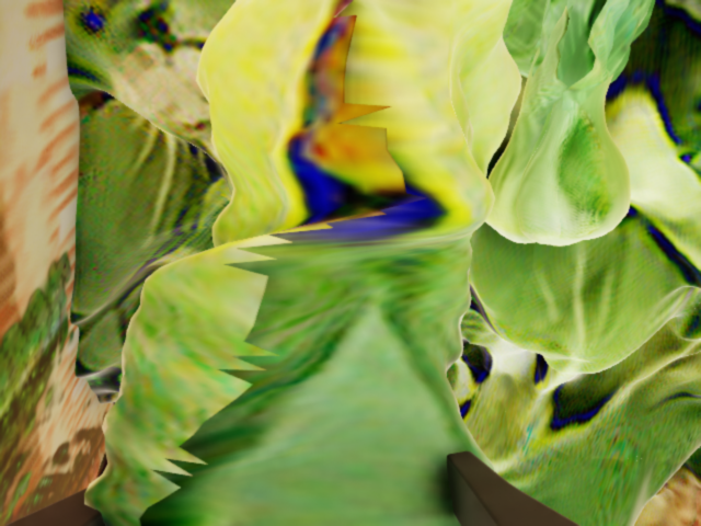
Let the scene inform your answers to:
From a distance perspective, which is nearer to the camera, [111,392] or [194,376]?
[194,376]

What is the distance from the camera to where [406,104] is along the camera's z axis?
0.07 metres

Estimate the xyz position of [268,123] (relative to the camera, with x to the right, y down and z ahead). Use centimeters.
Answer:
(-1.1, -1.9, 6.9)

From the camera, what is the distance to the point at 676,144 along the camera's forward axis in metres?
0.21

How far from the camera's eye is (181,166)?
249mm

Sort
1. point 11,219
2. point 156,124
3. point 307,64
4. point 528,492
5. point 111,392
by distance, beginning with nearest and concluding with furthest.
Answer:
point 307,64 → point 11,219 → point 156,124 → point 528,492 → point 111,392

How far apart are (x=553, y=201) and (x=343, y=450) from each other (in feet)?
0.41

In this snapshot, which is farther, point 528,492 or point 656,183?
point 528,492

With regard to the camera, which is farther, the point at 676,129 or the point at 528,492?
the point at 528,492

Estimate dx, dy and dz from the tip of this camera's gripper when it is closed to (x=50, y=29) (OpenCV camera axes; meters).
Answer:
(-0.101, -0.130, 0.063)

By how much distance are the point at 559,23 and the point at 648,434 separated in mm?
249

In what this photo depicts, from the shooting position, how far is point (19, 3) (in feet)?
0.52

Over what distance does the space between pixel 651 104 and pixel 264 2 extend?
197 mm

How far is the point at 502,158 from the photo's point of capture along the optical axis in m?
0.20

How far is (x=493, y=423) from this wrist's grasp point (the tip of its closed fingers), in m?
0.19

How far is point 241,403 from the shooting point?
77 millimetres

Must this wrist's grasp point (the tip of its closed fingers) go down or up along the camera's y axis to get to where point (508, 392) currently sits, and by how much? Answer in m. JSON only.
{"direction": "down", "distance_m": 0.031}

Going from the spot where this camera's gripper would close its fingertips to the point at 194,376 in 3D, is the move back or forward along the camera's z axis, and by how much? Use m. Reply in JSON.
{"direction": "back", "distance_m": 0.050}

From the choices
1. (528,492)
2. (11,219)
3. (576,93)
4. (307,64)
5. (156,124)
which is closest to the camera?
(307,64)

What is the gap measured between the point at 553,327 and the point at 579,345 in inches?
0.57

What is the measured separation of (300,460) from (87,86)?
0.629 feet

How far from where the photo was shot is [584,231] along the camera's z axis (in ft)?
0.58

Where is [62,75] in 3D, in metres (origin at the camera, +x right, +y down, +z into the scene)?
(-0.114, -0.075, 0.198)

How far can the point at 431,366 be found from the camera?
98 millimetres

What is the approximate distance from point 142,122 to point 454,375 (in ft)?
0.71

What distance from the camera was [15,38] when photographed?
0.531 feet

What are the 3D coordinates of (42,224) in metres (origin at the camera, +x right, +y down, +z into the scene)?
(-0.130, -0.016, 0.209)
